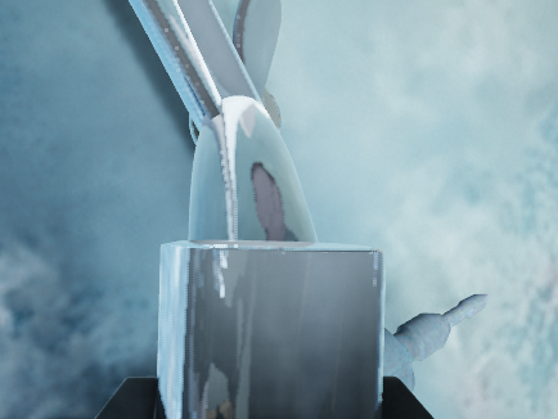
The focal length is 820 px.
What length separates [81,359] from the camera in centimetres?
27.9

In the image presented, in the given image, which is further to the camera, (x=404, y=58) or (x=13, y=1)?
(x=404, y=58)

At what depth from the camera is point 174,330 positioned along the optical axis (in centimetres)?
8.0

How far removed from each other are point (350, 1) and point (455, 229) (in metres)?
0.111

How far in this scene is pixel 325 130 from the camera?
33.6cm

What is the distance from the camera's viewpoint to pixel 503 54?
0.391m

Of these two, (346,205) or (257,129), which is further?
(346,205)

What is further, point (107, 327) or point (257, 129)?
point (107, 327)

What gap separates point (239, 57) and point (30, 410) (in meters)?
0.142

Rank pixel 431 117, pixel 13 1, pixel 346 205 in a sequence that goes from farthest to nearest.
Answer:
pixel 431 117
pixel 346 205
pixel 13 1

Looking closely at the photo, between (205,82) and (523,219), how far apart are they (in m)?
0.267

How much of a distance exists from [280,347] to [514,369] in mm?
336

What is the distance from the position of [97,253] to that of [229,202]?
18.5 cm

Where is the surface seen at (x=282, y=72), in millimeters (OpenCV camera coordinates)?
(1, -55, 326)

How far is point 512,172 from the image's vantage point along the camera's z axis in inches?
15.40

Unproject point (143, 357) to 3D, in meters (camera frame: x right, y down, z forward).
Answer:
(-0.049, 0.053, 0.291)

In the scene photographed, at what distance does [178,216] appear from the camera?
0.984 ft

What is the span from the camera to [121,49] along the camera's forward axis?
290mm

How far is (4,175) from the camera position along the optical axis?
0.266 meters

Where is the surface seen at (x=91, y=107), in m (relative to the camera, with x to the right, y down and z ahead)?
(-0.066, -0.036, 0.283)

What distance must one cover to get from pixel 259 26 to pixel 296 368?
0.160 m

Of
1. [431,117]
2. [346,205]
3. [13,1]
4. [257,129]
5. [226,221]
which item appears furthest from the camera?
[431,117]

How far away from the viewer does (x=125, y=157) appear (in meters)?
0.289
